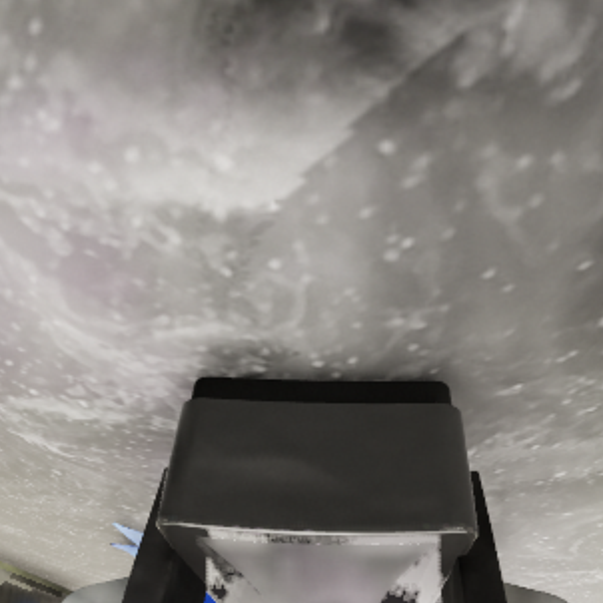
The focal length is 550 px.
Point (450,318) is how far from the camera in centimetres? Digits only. 8.3
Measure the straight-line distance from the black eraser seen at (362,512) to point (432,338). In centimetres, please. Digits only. 3.0
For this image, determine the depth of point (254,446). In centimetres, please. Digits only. 8.3
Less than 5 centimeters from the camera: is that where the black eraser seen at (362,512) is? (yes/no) no
